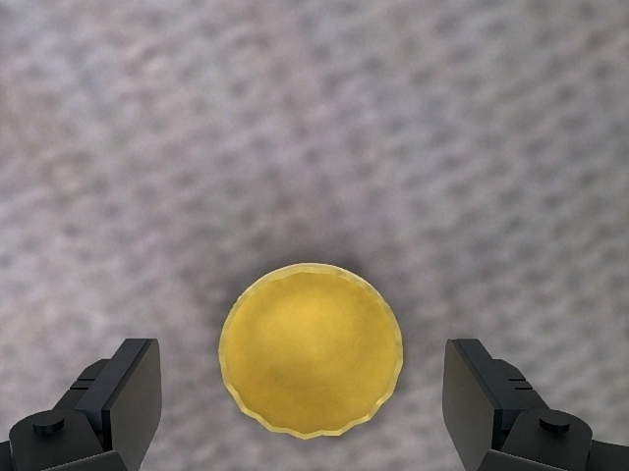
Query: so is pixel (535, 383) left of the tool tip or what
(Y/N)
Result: N.
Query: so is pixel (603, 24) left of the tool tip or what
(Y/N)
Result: N.
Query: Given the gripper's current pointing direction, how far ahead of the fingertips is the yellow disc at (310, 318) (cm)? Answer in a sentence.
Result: In the pointing direction, the distance still to close between the jaws and the yellow disc at (310, 318) is 2.5 cm.
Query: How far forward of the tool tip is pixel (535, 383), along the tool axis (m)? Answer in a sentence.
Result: Projected onto the approach axis, the distance from the fingertips to pixel (535, 383) comes to 0.029 m.
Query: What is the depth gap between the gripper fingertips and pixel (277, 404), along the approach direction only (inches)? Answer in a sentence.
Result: The along-axis distance from the fingertips to pixel (277, 404) works out to 0.7 in.
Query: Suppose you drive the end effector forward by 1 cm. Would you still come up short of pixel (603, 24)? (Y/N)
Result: Y.
